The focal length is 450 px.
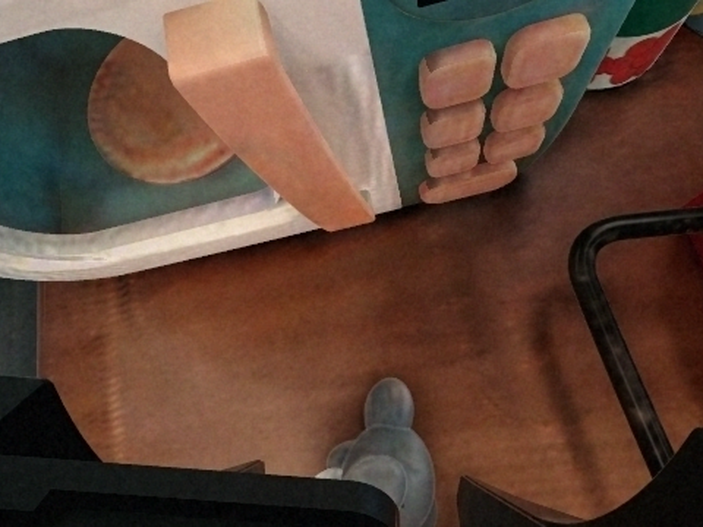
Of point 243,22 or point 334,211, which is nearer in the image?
point 243,22

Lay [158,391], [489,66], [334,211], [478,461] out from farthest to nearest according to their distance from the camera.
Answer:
[158,391] > [478,461] > [334,211] > [489,66]

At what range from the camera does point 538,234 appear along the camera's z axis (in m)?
0.187

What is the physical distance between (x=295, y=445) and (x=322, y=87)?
0.140 m

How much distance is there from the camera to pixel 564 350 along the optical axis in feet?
0.573

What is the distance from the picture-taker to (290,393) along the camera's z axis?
191mm

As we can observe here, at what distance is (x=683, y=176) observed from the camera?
18.1cm

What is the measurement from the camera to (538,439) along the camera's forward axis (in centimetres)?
16.9

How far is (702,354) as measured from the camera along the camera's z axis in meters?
0.165

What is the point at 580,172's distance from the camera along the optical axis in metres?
0.189

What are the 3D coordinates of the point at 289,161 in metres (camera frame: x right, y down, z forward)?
(-0.014, -0.024, 0.107)

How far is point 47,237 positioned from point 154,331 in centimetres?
5.7

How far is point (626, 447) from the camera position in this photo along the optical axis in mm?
163

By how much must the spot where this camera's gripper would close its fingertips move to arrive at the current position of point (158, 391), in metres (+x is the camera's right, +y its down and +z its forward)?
(-0.087, -0.017, 0.050)

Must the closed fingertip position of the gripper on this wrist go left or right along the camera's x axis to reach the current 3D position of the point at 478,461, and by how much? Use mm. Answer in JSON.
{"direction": "right", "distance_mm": 45}

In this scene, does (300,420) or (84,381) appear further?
(84,381)

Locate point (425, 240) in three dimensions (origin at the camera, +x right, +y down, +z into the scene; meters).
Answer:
(0.032, -0.010, 0.195)

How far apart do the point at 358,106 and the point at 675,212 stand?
10.4 cm

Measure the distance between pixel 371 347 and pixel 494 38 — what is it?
0.125 meters

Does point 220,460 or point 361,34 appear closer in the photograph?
point 361,34

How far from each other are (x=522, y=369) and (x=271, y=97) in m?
0.142

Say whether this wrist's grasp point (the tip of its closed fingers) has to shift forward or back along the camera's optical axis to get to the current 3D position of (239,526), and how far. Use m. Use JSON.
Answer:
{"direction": "back", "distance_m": 0.114}

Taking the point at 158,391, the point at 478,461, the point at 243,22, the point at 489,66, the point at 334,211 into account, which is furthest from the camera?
the point at 158,391

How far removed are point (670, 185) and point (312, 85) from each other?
0.160 meters

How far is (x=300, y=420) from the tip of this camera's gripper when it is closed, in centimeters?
4.4

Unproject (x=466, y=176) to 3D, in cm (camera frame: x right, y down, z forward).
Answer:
(4.3, -3.2, 16.5)

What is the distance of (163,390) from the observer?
0.201 m
